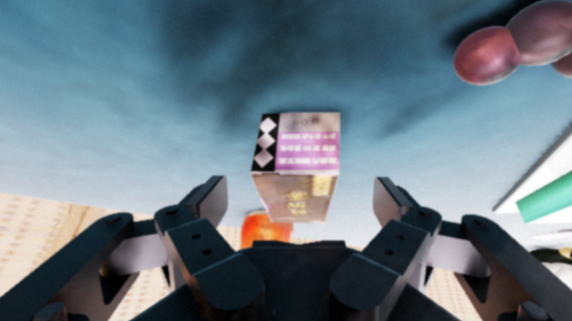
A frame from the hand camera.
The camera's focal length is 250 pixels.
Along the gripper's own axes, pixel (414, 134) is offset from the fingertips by 0.07 m to the right, 0.03 m up and 0.01 m forward.
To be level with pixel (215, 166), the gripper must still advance 0.05 m.
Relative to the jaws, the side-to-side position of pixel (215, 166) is 0.07 m to the left.
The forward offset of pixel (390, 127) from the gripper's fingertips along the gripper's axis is 0.01 m.
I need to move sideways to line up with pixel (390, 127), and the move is 0.06 m to the right.
